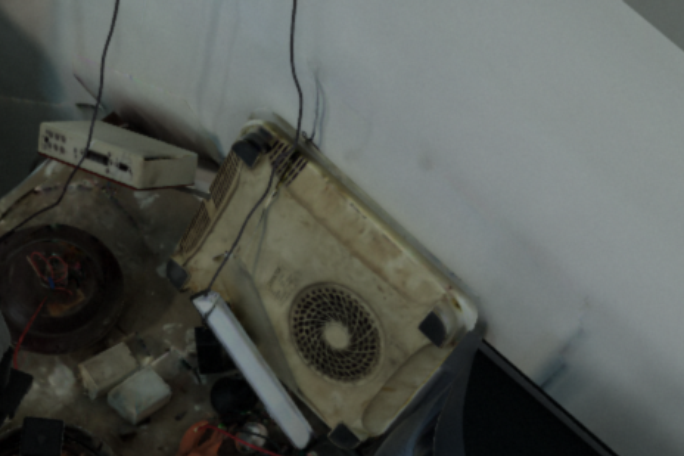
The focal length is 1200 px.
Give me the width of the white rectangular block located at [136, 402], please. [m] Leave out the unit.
0.08
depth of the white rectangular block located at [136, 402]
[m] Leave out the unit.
1.55
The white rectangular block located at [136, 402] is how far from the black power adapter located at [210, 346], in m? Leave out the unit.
0.12
